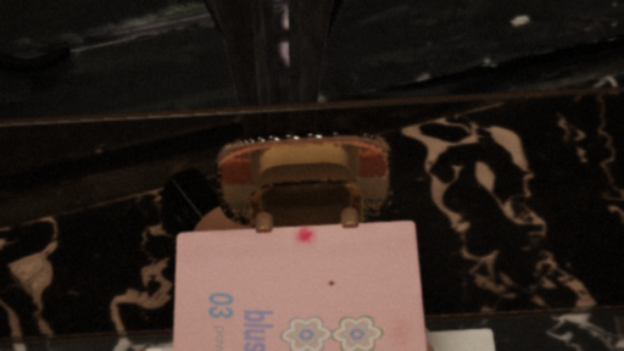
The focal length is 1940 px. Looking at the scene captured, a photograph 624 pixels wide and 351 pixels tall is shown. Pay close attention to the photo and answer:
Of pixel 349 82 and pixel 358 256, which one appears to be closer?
pixel 358 256

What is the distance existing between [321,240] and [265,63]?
64 millimetres

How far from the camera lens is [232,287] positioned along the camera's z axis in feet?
1.329

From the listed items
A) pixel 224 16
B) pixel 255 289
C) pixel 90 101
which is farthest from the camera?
pixel 90 101

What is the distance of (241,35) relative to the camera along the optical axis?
0.458m

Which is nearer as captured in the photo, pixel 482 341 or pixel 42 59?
pixel 482 341

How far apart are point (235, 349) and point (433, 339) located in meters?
0.049

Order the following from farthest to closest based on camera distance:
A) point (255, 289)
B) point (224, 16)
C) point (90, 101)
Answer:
point (90, 101) > point (224, 16) > point (255, 289)

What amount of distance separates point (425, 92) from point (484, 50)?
3.3cm

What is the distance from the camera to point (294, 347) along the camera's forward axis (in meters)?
0.392

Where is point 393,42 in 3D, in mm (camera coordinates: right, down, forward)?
(32, -53, 764)

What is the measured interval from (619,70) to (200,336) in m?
0.395

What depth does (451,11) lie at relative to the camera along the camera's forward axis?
776 millimetres

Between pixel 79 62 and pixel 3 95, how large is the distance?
34mm

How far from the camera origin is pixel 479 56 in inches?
29.72

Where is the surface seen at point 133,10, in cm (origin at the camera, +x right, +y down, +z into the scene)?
(-7.2, -6.6, 77.8)

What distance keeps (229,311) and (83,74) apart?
371 millimetres

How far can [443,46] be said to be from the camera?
29.93 inches

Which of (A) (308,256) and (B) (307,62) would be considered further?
(B) (307,62)

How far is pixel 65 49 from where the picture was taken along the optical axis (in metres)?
0.756

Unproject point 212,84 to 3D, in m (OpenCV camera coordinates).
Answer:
(-0.038, -0.035, 0.749)

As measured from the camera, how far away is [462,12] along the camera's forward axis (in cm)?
77.5

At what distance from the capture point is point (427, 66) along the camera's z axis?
0.752 metres
